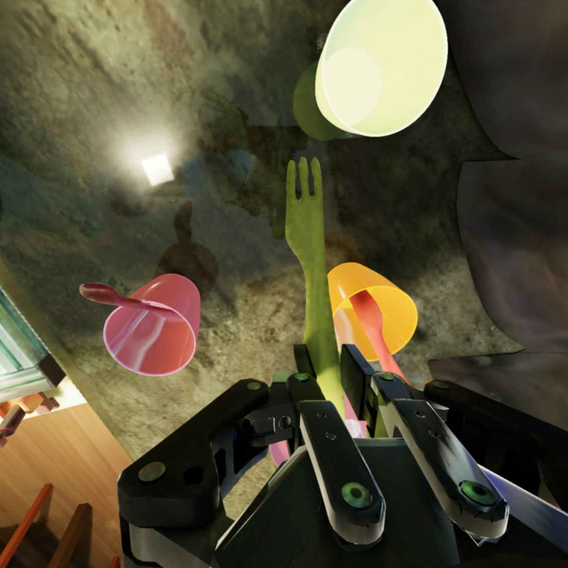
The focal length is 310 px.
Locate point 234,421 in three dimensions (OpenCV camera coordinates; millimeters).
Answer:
(-16, 44, 96)

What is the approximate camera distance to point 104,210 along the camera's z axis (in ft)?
0.953

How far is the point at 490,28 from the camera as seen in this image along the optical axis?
246 millimetres

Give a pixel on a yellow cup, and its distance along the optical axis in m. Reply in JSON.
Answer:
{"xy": [363, 53], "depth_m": 0.259}

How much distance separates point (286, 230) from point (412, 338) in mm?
268

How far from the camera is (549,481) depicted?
8.3cm

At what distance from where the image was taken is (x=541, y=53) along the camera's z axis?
0.786 ft

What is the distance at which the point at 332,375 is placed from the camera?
0.164 m

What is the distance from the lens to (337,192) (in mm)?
302

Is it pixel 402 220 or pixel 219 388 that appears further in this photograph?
pixel 219 388

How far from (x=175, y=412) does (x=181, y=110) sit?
0.347 meters

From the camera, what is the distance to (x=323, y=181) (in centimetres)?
29.7

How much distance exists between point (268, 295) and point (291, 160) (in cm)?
17.6

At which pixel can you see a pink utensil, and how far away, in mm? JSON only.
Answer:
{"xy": [99, 291], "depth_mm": 187}

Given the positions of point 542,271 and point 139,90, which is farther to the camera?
point 542,271

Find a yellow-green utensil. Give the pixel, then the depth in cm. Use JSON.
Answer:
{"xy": [308, 229], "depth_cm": 17.9}

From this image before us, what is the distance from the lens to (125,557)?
0.230 feet

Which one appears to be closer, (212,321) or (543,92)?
(543,92)

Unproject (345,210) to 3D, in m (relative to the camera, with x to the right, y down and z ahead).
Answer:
(0.060, -0.072, 0.309)

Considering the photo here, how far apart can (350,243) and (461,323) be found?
17.4 centimetres
